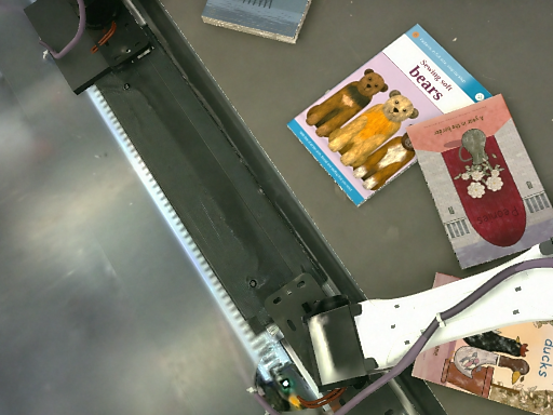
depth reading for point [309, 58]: 85 centimeters
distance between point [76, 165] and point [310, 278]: 38 centimeters
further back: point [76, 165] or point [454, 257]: point [76, 165]
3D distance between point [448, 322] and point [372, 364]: 8 centimeters
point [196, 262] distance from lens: 79 centimeters
